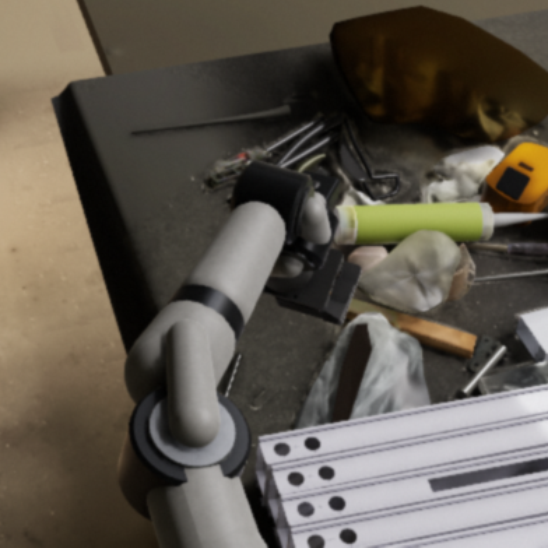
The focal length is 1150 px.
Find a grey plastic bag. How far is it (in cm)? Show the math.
Location: (415, 291)
Endpoints: (383, 258), (451, 281)
Apparent size = √((451 − 383)² + (281 − 258)²) = 72 px
True size ≈ 8.9 cm
Depth = focal length × true size ÷ apparent size = 1150 × 8.9 ÷ 72 = 142.2 cm
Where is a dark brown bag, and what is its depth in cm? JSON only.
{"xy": [505, 99], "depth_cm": 162.0}
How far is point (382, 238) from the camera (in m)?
1.49
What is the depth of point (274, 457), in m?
1.19
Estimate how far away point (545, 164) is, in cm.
158.1
